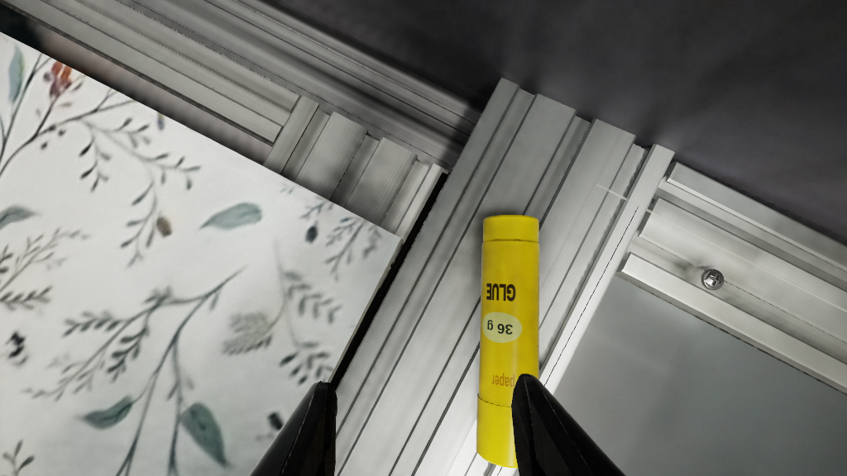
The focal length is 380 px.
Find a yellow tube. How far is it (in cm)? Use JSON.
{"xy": [500, 355], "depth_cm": 15.0}
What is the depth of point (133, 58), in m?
0.204
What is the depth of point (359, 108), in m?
0.231
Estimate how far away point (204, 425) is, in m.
0.173
